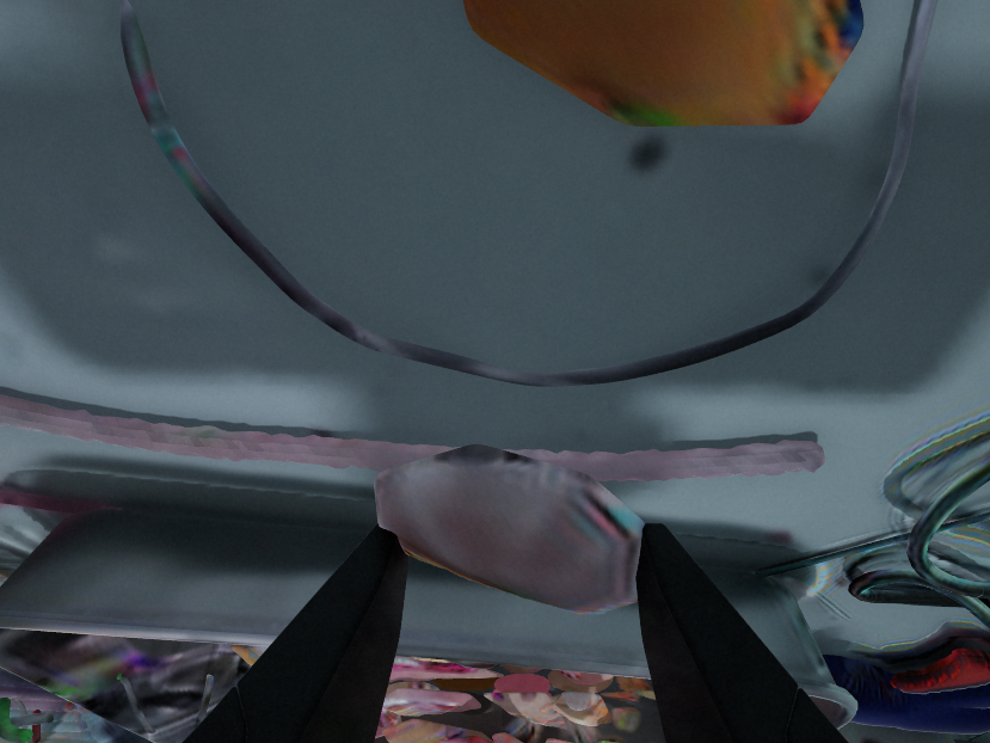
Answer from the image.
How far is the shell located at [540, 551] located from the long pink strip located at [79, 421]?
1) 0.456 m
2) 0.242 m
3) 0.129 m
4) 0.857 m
3) 0.129 m
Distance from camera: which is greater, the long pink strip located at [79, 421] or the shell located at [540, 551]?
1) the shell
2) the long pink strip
2) the long pink strip
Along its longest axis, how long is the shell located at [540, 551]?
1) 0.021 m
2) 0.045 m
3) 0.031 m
2) 0.045 m
